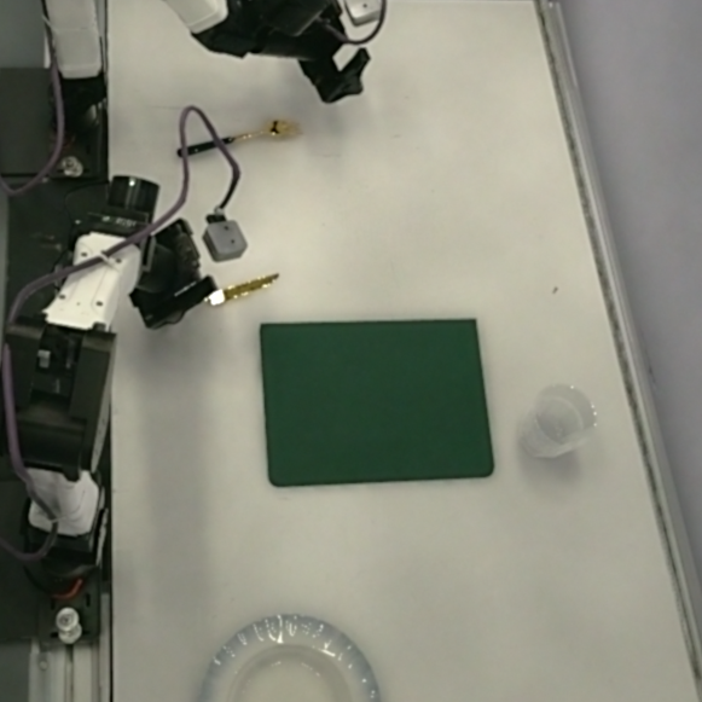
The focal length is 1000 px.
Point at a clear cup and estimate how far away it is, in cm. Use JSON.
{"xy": [567, 425], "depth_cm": 133.0}
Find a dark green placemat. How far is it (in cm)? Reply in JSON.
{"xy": [323, 415], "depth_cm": 130.5}
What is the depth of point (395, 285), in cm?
141.5
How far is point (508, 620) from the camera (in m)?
1.235
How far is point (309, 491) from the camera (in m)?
1.272
